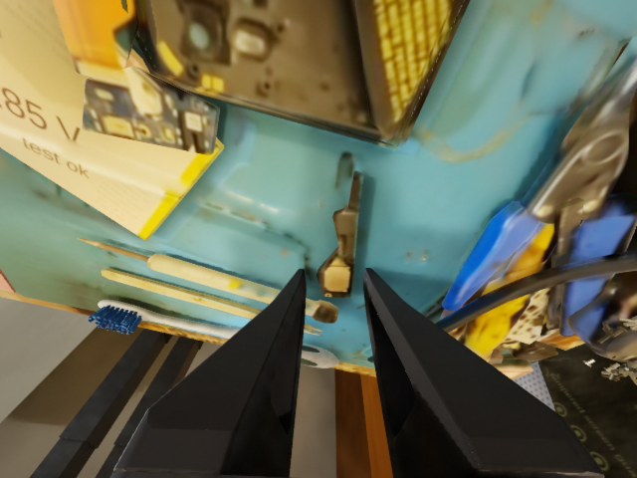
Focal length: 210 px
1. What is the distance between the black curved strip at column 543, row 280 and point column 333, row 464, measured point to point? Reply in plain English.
My estimate is 200.2 centimeters.
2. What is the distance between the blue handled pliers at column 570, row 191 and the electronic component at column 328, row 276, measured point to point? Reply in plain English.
My estimate is 9.2 centimeters.
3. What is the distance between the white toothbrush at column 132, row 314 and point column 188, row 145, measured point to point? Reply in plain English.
My estimate is 11.5 centimeters.
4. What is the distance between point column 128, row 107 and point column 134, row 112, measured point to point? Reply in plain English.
My estimate is 0.2 centimeters.
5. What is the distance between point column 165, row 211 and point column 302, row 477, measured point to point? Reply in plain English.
My estimate is 193.2 centimeters.
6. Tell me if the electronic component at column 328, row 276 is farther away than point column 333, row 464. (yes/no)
no
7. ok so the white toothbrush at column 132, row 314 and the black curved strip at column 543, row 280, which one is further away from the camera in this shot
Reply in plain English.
It's the white toothbrush.
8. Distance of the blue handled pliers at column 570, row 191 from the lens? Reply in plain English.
That's 6.8 centimeters.
